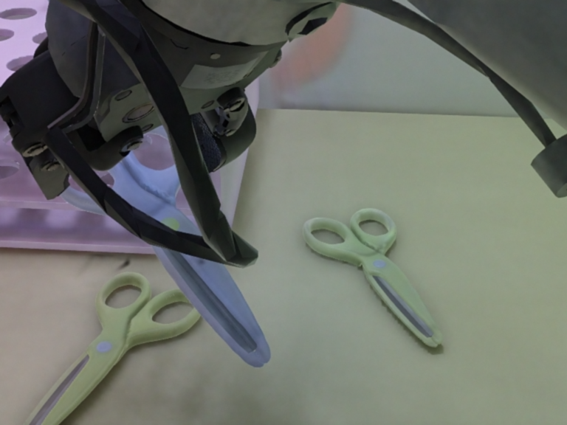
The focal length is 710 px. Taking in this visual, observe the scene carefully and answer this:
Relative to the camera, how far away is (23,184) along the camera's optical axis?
453 millimetres

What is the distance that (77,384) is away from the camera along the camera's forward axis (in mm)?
357

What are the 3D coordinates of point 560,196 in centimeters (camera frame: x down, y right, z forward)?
(-0.3, 4.9, 12.7)

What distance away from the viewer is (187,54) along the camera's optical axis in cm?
19.3

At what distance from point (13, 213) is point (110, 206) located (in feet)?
1.07

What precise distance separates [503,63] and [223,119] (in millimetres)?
209

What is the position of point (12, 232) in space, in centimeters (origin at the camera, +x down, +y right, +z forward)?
(1.3, -17.7, 46.5)

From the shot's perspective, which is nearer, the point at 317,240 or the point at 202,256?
the point at 202,256

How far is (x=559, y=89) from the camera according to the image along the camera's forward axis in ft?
0.24

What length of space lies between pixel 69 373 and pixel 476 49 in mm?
328

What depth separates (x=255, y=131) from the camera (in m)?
0.31

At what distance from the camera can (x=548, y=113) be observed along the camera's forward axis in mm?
81

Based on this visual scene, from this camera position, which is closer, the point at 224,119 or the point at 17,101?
the point at 17,101

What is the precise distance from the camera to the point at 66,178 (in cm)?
28.4

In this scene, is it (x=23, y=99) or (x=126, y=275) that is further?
(x=126, y=275)

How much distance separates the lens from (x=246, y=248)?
15.7 cm

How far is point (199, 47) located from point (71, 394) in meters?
0.23

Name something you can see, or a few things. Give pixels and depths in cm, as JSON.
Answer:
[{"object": "green scissors", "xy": [396, 286], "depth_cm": 42.4}, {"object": "light blue scissors", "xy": [237, 319], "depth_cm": 27.7}]
